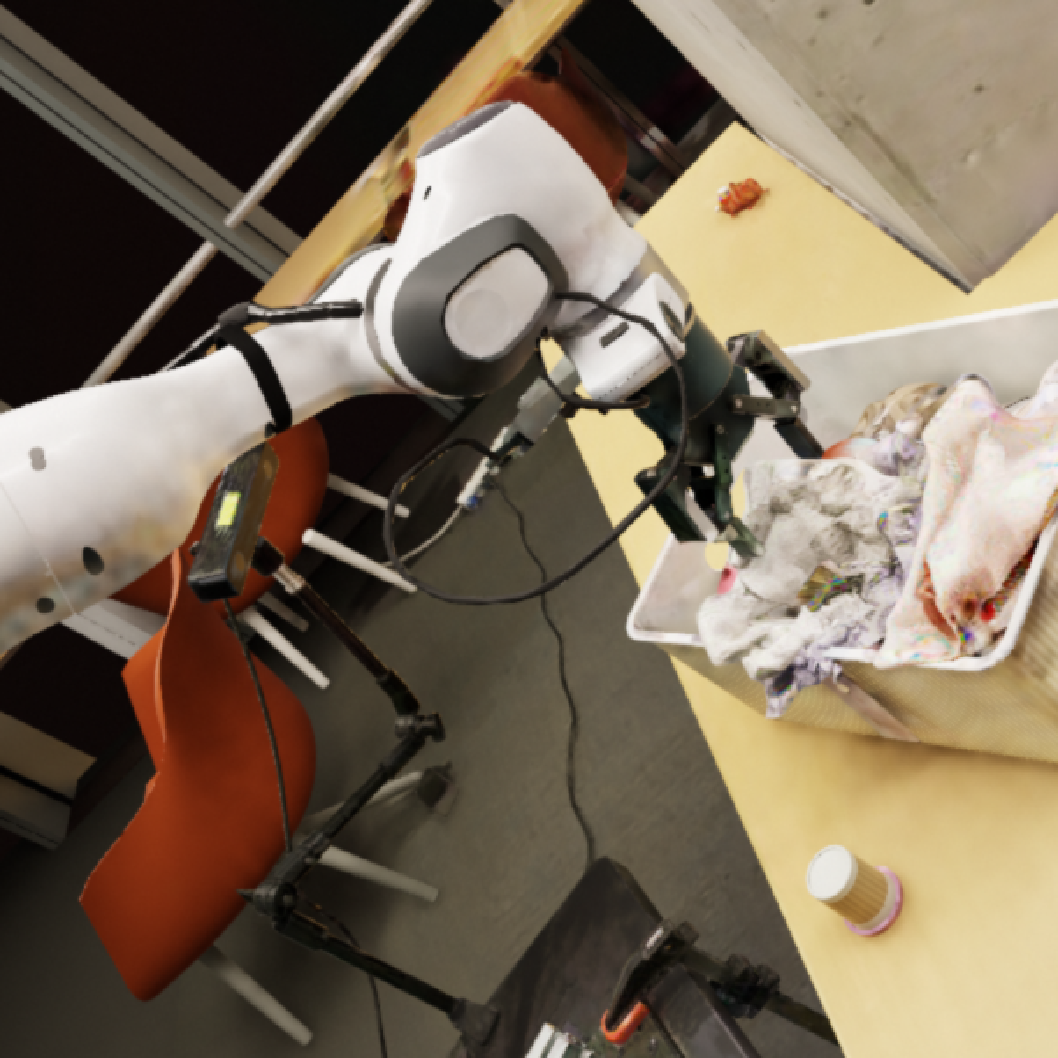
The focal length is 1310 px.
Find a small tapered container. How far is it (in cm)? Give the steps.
Position in the image: (840, 891)
Endpoints: (812, 861), (890, 913)
Size in pixels = sqrt((890 - 812)**2 + (913 - 861)**2) = 94 px
Physical size ~ 6.4 cm
Distance = focal length * physical size / size in pixels = 1310 * 6.4 / 94 = 89.2 cm
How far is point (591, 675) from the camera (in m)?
2.777
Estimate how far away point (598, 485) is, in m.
1.604
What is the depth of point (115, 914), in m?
2.360
